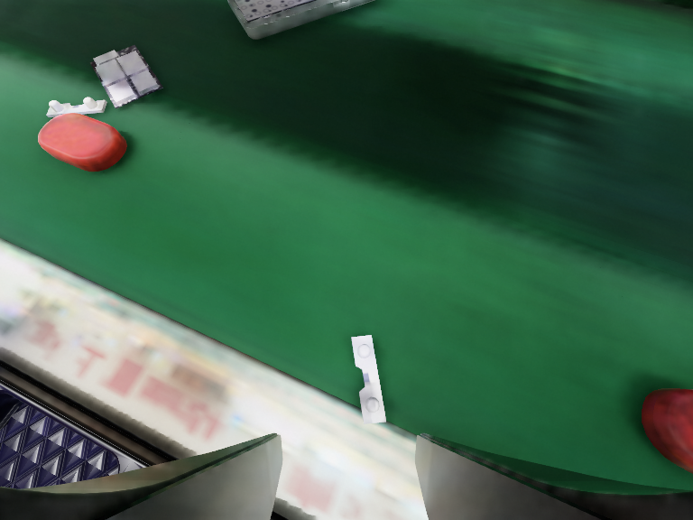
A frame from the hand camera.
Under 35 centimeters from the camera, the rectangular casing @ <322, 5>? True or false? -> True
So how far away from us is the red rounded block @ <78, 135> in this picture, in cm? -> 20.2 centimeters from the camera.
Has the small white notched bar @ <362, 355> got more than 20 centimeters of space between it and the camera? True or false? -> False
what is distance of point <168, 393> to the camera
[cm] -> Close to 15.1 centimeters.
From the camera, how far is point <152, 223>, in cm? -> Around 19.0 centimeters.
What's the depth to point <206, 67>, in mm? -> About 246 millimeters.
